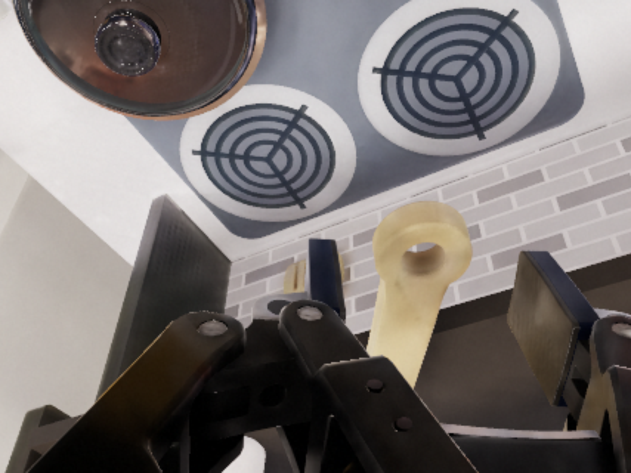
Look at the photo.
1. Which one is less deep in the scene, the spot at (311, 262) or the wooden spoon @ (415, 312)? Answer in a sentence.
The spot at (311, 262) is in front.
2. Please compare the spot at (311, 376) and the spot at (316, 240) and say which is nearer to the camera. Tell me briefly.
Closer: the spot at (311, 376)
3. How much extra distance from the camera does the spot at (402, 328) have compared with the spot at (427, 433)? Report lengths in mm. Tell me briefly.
Around 118 millimeters deeper.
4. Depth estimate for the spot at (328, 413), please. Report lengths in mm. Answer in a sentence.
It's 100 millimeters away.
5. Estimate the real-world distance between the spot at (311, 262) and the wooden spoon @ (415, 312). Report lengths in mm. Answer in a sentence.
It's about 61 millimeters.
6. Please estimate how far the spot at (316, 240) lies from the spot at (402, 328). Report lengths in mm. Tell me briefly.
Best guess: 58 millimeters.
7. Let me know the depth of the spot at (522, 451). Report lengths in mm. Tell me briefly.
Around 98 millimeters.
